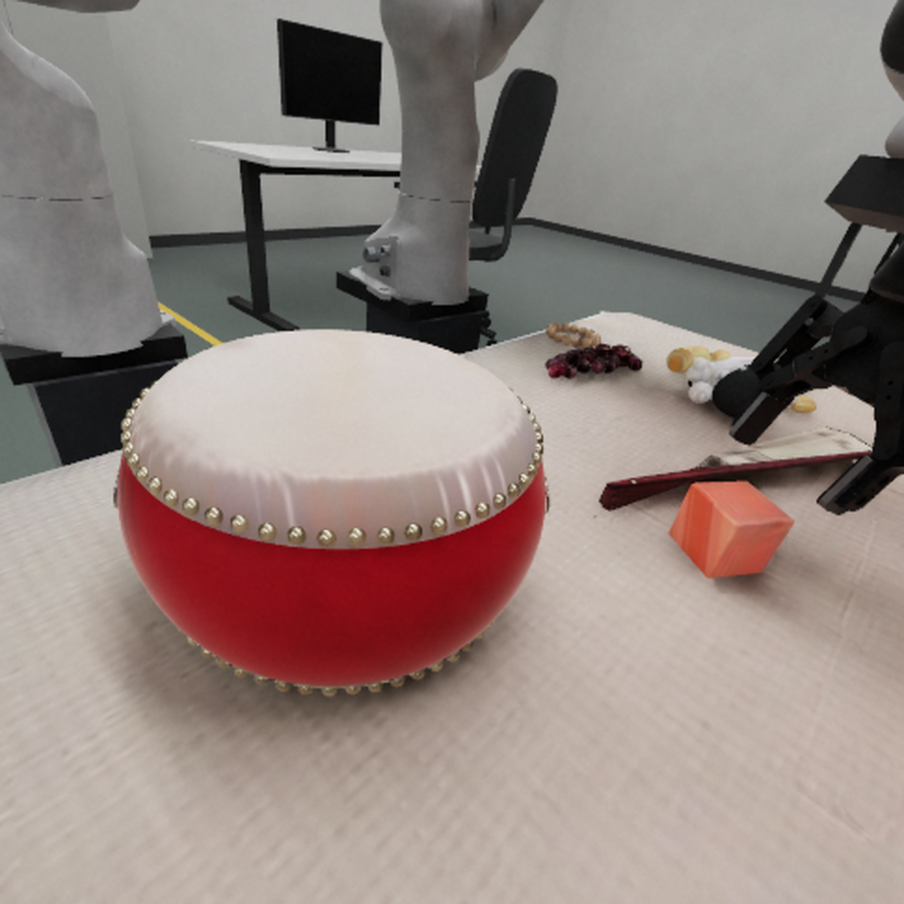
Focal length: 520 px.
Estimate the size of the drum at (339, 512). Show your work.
True size ≈ 20.0 cm
Endpoints: (119, 512), (548, 512)
Size in the image = 548 - 119 = 429 px
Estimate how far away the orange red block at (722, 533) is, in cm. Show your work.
True size ≈ 7.5 cm
Endpoints: (699, 569), (754, 487)
Size in the image = √((754 - 699)² + (569 - 487)²) = 99 px
Distance = focal length · true size / size in the image = 520 · 7.5 / 99 = 39.4 cm
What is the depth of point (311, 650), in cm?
22.2
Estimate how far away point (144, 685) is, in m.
0.271
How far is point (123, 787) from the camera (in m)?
0.230
